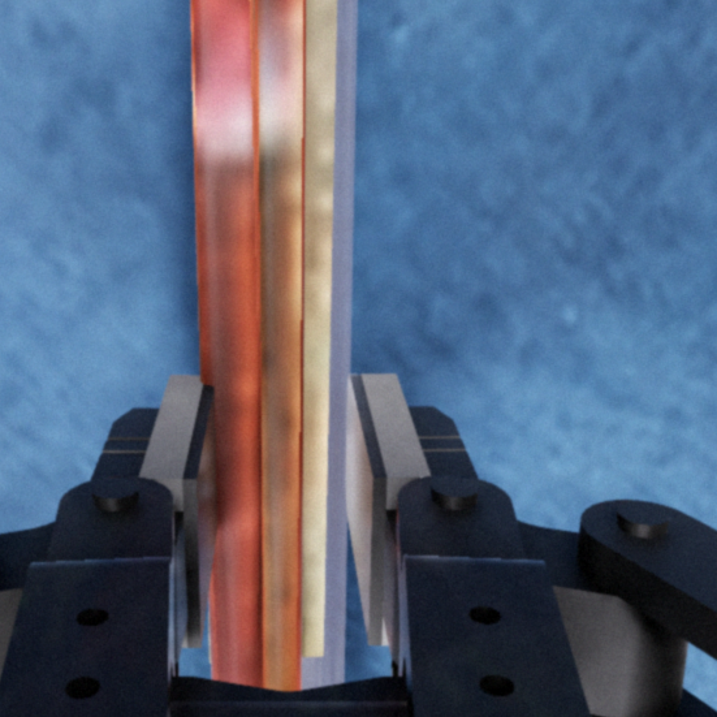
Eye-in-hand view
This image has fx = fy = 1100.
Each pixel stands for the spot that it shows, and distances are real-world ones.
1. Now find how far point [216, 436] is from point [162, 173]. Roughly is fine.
approximately 4 centimetres
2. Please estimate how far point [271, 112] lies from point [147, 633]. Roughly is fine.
approximately 8 centimetres
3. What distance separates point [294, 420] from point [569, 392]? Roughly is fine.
approximately 5 centimetres
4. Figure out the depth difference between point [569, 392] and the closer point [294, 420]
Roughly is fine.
approximately 3 centimetres
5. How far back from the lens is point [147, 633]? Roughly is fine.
approximately 8 centimetres
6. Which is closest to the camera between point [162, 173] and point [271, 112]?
point [271, 112]
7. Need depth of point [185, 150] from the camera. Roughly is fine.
approximately 16 centimetres
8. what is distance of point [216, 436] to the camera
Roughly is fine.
approximately 15 centimetres
